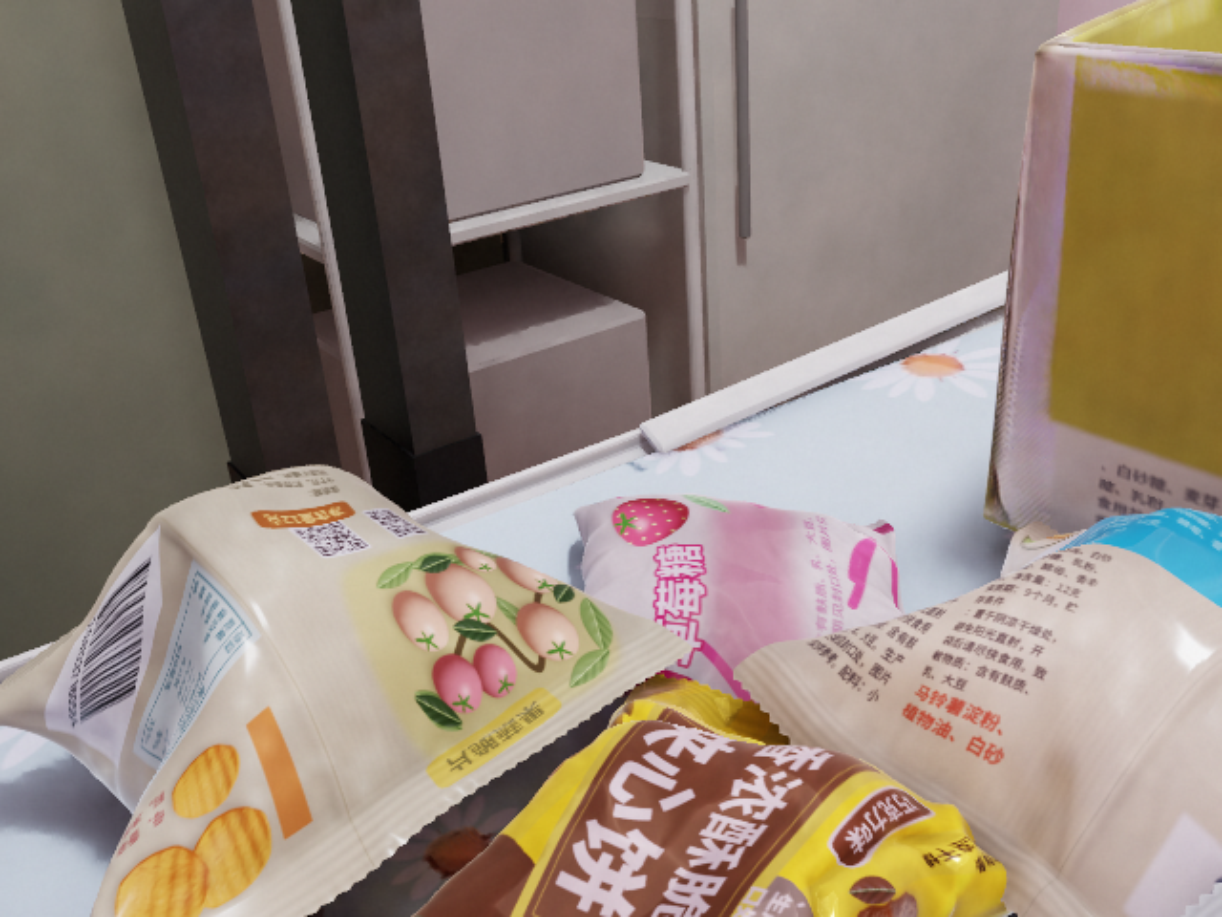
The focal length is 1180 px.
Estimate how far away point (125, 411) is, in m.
1.420
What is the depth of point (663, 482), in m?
0.359
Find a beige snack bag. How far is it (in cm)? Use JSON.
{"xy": [273, 618], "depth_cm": 19.2}
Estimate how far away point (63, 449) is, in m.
1.393
